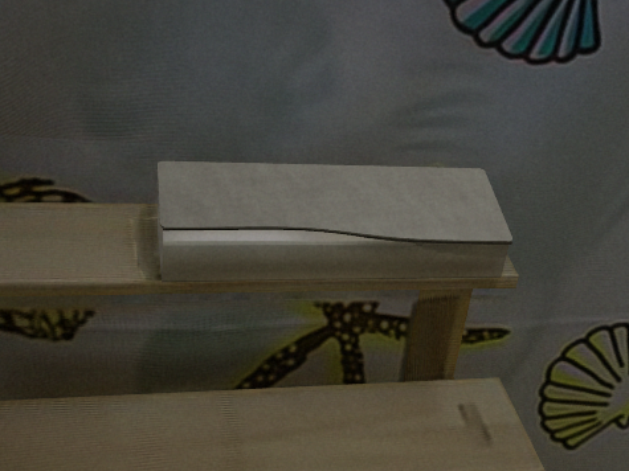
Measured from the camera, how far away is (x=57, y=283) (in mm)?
385

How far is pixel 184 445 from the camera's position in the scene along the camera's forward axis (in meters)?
0.393

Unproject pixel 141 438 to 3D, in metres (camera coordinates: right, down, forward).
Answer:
(-0.074, 0.087, 0.394)

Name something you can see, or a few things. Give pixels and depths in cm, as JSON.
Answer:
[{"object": "light wood step shelf", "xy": [229, 450], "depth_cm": 39.2}, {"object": "white rectangular box", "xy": [323, 226], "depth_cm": 39.9}]

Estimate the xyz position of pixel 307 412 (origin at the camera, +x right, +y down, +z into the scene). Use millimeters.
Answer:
(-3, 82, 419)

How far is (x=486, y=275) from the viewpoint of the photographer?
422 mm

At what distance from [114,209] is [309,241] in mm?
106

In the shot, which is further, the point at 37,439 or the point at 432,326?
the point at 432,326

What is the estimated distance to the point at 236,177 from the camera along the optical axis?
413 mm

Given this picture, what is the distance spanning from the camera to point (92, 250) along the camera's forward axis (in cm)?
40.9

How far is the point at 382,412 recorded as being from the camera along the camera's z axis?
0.424 m

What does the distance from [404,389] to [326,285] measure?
71 mm

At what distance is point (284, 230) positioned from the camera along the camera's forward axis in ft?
1.296

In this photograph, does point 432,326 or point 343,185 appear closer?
point 343,185

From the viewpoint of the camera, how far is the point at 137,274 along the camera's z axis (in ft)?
1.299

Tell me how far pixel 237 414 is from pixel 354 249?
0.092m

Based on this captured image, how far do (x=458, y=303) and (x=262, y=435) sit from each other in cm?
11.5

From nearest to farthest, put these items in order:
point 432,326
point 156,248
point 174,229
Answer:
point 174,229, point 156,248, point 432,326
